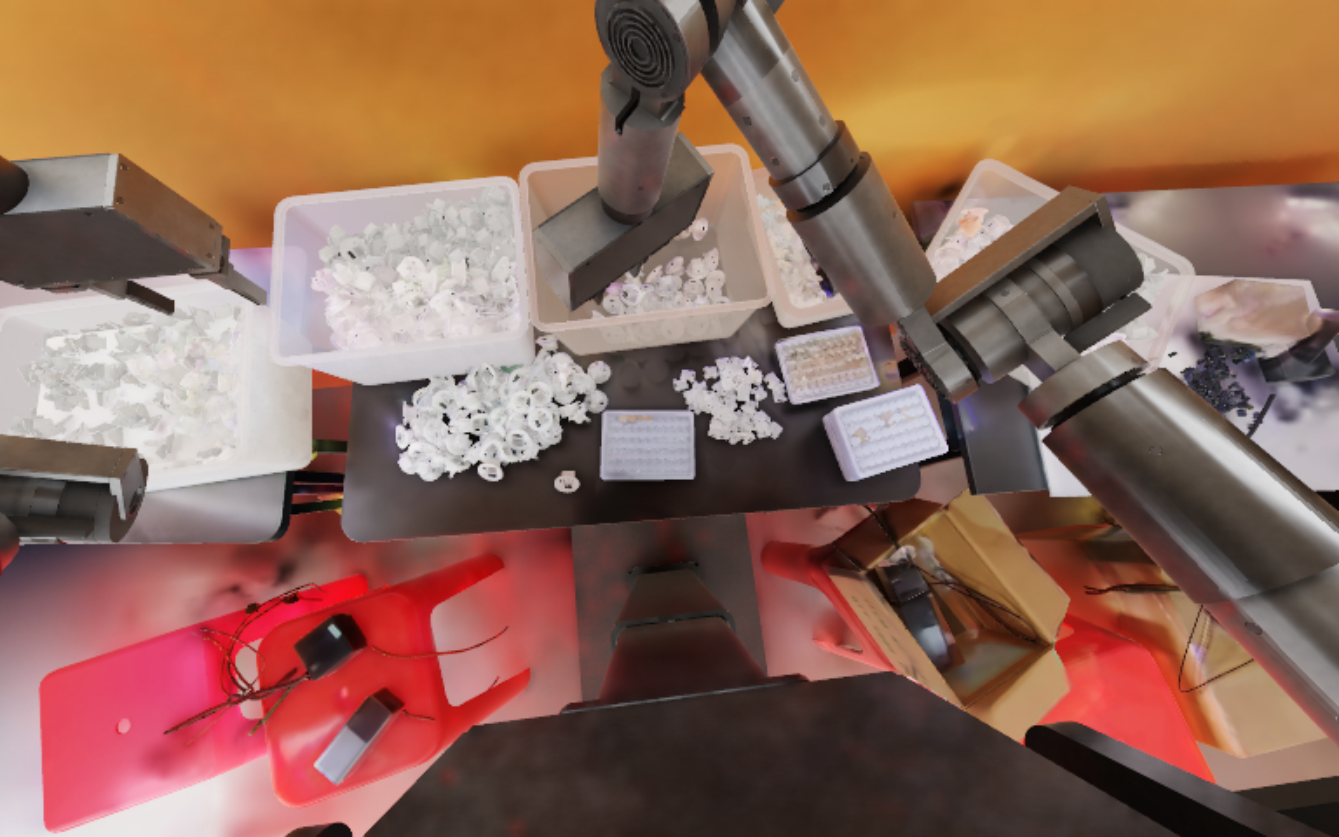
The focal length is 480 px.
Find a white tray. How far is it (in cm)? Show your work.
Location: (893, 442)
Opposite edges: (845, 443), (936, 416)
Size in pixels = √((936 − 845)² + (443 − 416)²) = 95 px
Actual size ≈ 13.0 cm
Depth = focal length × actual size ÷ size in pixels = 480 × 13.0 ÷ 95 = 65.7 cm
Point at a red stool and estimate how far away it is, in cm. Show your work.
Location: (131, 771)
Opposite edges: (122, 648), (169, 793)
Size in pixels = √((169 − 122)² + (793 − 648)²) = 152 px
Actual size ≈ 26.1 cm
Depth = focal length × actual size ÷ size in pixels = 480 × 26.1 ÷ 152 = 82.4 cm
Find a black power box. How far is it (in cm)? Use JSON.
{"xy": [333, 632], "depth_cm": 82.7}
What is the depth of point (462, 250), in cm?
61.0
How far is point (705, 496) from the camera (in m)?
0.665
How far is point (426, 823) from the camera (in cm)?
19.3
